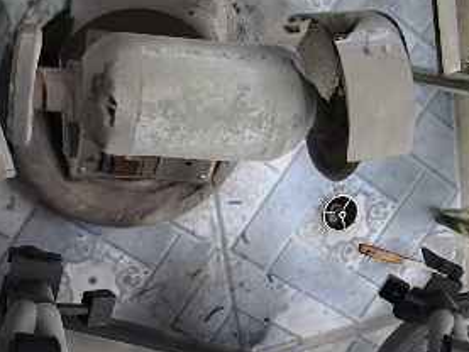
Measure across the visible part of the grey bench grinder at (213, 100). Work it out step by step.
Physical size ≈ 47.4 cm
Endpoints: (8, 109), (414, 92)
Size in the image = sqrt((414 - 8)^2 + (109 - 92)^2) = 406 px
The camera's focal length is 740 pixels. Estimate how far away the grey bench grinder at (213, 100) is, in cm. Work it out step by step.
Distance from the camera = focal length * physical size / size in the image = 740 * 47.4 / 406 = 86.4 cm
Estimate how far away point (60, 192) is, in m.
1.210
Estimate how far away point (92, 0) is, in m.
1.152
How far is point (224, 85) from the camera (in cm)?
86.8
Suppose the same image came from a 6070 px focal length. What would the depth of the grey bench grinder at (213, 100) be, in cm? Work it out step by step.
Distance from the camera = focal length * physical size / size in the image = 6070 * 47.4 / 406 = 708.7 cm
